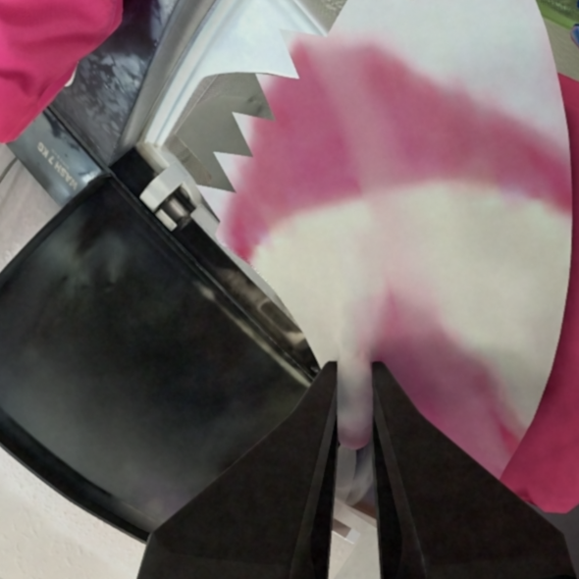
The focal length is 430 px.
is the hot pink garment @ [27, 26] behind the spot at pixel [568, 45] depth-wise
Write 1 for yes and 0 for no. 0
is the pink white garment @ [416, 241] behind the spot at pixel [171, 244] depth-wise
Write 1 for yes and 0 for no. 0
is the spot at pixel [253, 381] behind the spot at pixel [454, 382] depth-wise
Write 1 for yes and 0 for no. 1
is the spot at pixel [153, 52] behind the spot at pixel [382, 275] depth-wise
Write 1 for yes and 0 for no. 1
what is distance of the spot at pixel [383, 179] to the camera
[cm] Around 9.8 cm
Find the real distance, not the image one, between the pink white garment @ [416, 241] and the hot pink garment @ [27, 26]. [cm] Around 22.7 cm
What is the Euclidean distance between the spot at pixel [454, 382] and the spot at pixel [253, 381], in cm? Around 40.5 cm
